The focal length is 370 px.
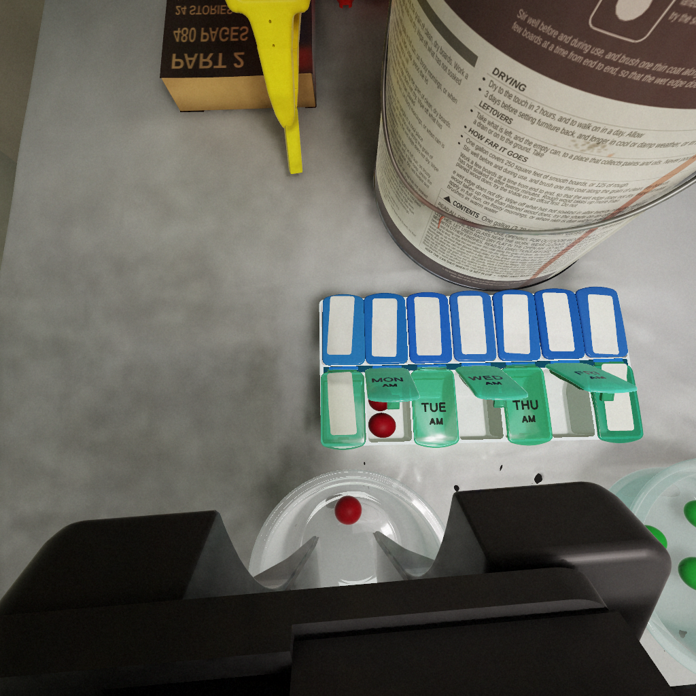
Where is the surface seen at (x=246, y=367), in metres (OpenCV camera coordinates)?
(-0.068, 0.013, 0.251)

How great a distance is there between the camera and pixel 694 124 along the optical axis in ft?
0.381

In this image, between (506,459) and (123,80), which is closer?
(506,459)

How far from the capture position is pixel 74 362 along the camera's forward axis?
9.86 inches

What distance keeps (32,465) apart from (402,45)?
31.2 centimetres

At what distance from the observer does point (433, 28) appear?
0.129 metres

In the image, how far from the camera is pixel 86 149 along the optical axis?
11.19 inches

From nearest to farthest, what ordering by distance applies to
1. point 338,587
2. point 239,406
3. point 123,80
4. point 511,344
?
point 338,587
point 511,344
point 239,406
point 123,80

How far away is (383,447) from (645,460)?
16.7cm

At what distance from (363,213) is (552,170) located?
0.490 feet

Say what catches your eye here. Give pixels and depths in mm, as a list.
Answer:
- red ball (384, 423): 224 mm
- red pretend pill (348, 507): 212 mm

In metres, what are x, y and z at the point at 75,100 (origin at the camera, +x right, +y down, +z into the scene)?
(-0.214, -0.194, 0.293)

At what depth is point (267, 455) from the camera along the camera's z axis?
0.238 meters

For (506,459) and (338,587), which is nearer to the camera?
(338,587)

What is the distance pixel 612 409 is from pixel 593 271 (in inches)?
4.12

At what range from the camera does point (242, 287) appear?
0.261 m

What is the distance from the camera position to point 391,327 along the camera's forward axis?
222mm

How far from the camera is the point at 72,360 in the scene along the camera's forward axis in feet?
0.823
